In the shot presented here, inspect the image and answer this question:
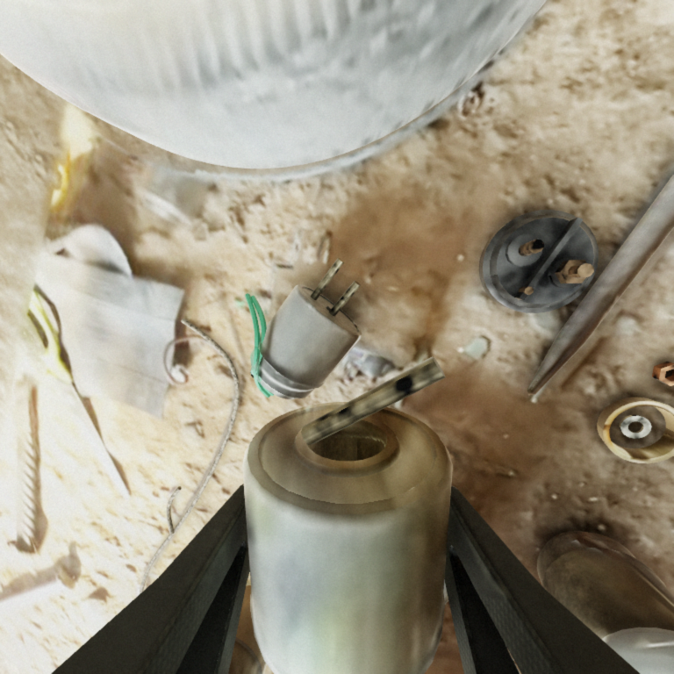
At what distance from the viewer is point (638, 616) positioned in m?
0.153

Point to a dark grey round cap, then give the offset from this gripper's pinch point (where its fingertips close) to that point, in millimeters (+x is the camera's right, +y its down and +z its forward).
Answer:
(548, 261), offset (122, -97, 74)

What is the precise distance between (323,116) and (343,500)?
162 millimetres

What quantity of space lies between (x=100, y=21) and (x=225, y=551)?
0.625 feet

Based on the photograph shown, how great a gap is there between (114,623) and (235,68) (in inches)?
6.67

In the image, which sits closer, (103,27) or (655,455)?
(103,27)

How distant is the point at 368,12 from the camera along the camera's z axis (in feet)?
0.333

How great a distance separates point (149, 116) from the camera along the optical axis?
0.455 ft

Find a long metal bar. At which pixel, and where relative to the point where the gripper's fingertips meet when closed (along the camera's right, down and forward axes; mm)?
(639, 246), offset (175, -106, 75)

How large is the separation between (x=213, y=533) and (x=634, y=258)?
0.814ft

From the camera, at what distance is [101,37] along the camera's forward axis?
0.114 metres

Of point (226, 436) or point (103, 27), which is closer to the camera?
point (103, 27)

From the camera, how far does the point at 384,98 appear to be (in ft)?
0.454

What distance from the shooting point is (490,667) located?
65 mm

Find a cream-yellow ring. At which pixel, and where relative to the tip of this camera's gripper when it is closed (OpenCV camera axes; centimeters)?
(659, 448), offset (21.5, 2.4, 9.9)

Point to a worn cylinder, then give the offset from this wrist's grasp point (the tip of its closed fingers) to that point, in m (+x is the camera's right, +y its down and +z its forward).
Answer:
(375, 555), offset (0.004, -0.008, -0.036)

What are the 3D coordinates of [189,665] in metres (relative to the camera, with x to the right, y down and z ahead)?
(-0.034, 0.076, 0.066)

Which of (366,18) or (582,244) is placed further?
(582,244)

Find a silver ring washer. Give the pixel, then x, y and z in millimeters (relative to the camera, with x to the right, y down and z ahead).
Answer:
(646, 428), at (212, 63, 195)

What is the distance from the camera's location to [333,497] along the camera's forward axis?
62mm

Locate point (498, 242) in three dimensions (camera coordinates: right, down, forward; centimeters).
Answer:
(10.4, -6.1, 18.4)

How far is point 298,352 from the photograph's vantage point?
0.605 feet
